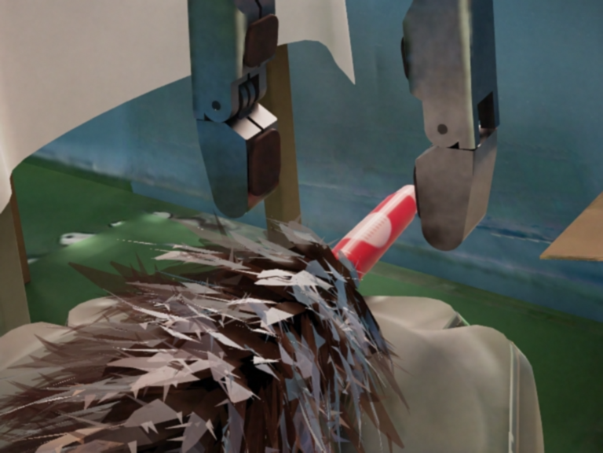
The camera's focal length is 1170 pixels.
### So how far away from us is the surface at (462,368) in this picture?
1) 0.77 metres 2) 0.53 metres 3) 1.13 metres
2) 0.53 metres

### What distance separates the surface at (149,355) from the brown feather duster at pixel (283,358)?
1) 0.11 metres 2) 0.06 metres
2) 0.06 metres

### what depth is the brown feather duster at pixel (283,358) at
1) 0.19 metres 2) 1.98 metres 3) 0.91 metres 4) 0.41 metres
4) 0.41 metres

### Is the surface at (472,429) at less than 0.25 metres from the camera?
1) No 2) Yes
1) No

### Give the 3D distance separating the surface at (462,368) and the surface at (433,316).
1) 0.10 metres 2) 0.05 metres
2) 0.05 metres

